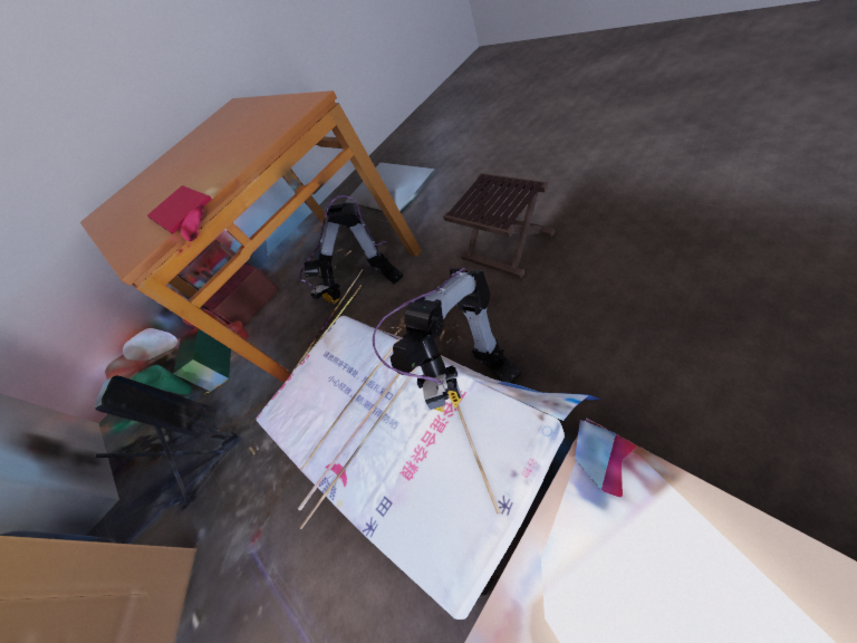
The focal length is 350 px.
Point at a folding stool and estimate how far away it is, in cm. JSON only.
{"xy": [488, 224], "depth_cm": 135.0}
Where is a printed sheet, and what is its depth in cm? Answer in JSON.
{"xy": [529, 396], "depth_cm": 90.5}
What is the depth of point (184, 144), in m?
1.604
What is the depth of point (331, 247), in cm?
160.0
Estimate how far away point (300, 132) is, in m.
1.211
